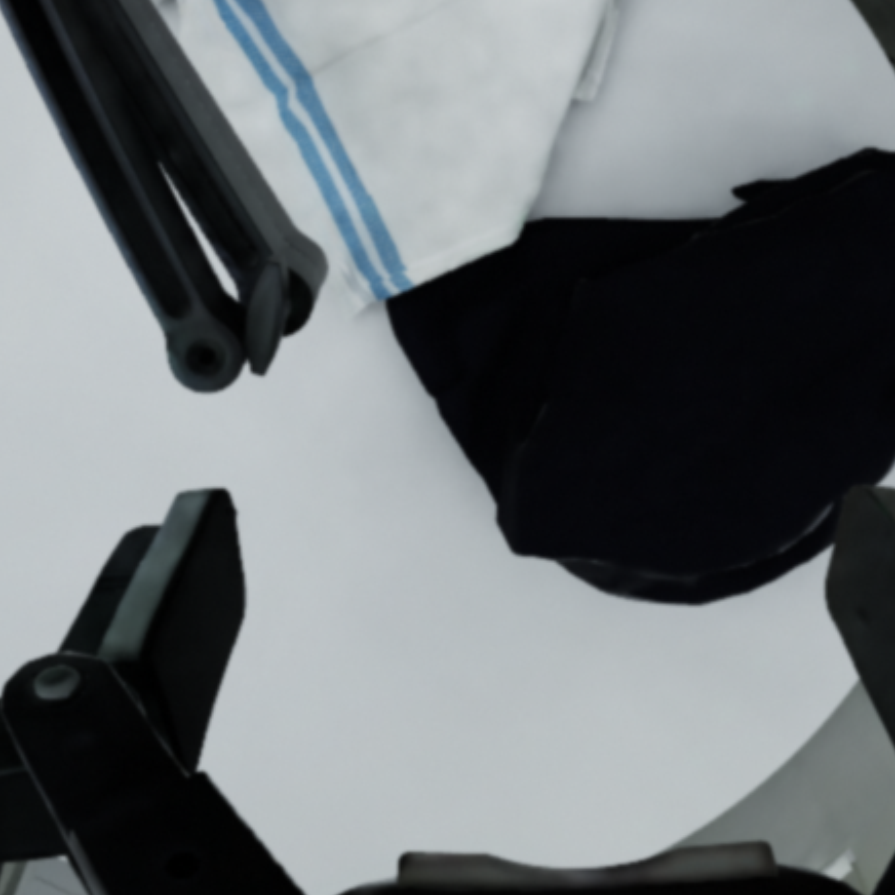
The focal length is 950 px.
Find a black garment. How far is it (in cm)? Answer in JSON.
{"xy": [690, 473], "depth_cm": 48.8}
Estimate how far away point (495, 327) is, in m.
0.52
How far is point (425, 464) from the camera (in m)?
0.58
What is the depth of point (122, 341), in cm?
54.0
